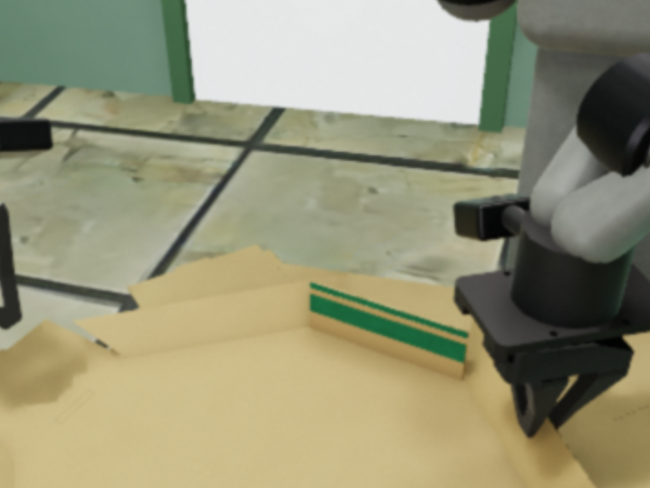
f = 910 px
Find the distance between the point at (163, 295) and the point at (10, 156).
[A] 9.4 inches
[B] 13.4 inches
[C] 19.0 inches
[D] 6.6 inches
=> D
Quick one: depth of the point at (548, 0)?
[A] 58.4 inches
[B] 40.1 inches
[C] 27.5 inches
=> C
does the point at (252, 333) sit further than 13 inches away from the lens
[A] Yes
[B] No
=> A
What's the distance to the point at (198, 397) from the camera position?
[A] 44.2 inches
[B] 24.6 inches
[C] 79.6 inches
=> B
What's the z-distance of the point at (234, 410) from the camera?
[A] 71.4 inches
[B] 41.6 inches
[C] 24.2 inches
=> C
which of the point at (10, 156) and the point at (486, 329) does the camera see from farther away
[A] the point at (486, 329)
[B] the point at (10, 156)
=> B
